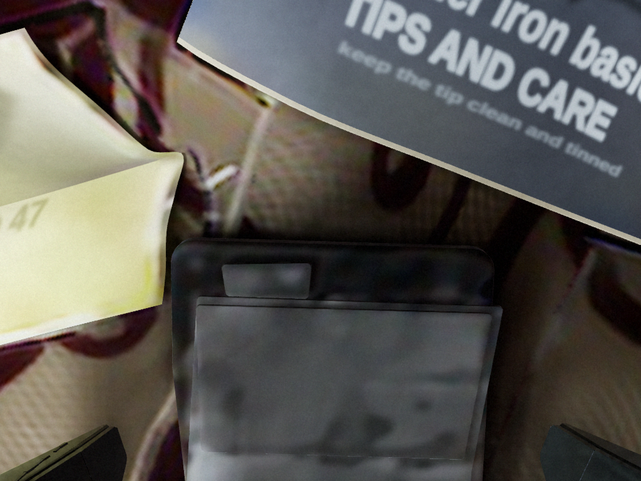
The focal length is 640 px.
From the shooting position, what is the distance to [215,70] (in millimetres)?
137

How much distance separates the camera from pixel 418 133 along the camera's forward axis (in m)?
0.14

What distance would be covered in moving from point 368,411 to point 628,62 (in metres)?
0.09

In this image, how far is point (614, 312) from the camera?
148 mm

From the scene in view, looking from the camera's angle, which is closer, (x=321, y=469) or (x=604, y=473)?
(x=604, y=473)

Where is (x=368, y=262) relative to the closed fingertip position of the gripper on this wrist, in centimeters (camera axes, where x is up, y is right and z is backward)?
(3.0, 0.8, -1.2)

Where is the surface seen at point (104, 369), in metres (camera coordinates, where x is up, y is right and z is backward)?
(-0.030, -0.051, -0.150)

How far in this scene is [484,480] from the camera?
0.518 feet

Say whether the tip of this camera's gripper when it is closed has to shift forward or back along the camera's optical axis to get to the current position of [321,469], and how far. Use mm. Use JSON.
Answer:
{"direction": "forward", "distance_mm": 23}

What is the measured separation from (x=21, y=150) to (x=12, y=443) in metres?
0.07

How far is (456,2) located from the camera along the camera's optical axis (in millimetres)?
129

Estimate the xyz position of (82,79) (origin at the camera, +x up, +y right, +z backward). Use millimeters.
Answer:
(34, -51, -136)

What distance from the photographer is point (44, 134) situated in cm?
13.1

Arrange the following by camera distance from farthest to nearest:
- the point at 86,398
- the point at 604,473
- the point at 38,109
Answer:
the point at 86,398 → the point at 38,109 → the point at 604,473

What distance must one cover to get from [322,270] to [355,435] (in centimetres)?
4.0

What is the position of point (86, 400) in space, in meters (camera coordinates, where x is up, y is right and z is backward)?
(-0.038, -0.056, -0.152)

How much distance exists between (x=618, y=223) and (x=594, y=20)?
0.04 metres

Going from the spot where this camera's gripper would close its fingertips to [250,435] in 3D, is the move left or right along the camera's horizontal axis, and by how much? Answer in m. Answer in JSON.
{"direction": "left", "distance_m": 0.019}

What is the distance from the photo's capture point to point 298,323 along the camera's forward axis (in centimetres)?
13.9

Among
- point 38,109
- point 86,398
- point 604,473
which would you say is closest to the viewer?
point 604,473

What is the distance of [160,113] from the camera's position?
0.454 feet

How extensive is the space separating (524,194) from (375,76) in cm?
4.2

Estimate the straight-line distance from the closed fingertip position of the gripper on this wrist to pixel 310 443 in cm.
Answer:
2.4

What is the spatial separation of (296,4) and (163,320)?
0.08 metres

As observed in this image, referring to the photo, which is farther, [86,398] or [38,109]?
[86,398]

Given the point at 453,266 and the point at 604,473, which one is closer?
the point at 604,473

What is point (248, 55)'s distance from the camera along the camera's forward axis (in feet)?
0.43
